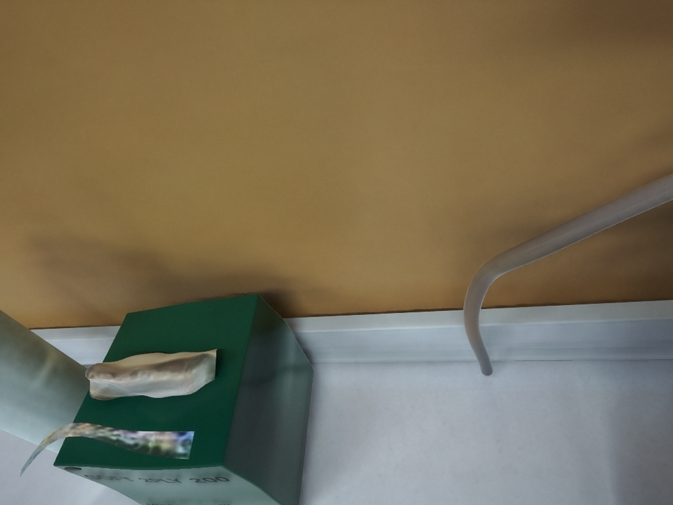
The picture puts the surface at (351, 428) at a depth of 32.8cm.
The estimated depth of the hose at pixel (639, 198) from the camera is 15.3cm.
The surface at (86, 354) appears at a camera distance of 45.3cm.
Relative to the camera, the surface at (631, 263) sits at a depth of 27.0cm.
The 3D distance between the surface at (43, 9) and the hose at pixel (639, 198) comes to 27.8cm.
